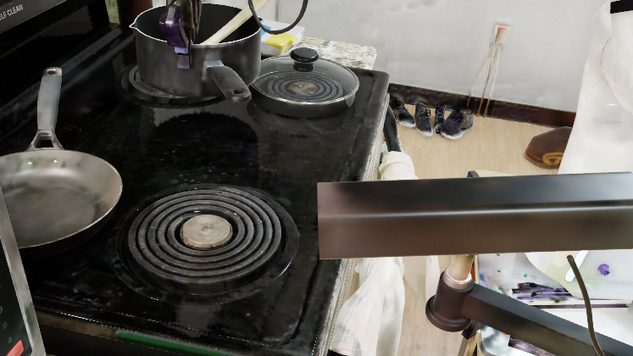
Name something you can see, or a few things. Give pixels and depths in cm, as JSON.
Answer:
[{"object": "glass lid", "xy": [309, 94], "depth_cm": 104.3}, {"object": "stove burner coil", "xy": [213, 237], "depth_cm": 74.8}, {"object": "frying pan", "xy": [59, 186], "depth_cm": 80.6}]

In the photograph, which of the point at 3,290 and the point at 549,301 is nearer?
the point at 3,290

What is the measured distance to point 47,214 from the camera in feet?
2.476

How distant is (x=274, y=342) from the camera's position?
0.636 meters

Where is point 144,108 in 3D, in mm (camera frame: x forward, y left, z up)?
(1039, 298, 120)

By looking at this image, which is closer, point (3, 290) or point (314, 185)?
point (3, 290)

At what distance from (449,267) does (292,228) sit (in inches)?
16.46

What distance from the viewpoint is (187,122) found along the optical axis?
1010 millimetres

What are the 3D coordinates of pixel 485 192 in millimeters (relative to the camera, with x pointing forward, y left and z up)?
(302, -84, -7)

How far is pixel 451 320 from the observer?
15.73 inches

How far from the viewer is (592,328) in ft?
1.082

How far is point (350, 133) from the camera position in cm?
101.8

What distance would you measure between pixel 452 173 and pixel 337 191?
240.0cm

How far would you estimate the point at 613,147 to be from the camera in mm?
785

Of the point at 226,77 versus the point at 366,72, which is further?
the point at 366,72

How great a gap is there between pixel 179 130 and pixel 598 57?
63.2cm

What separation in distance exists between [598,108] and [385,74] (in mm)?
487

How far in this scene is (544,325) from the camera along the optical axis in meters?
0.370
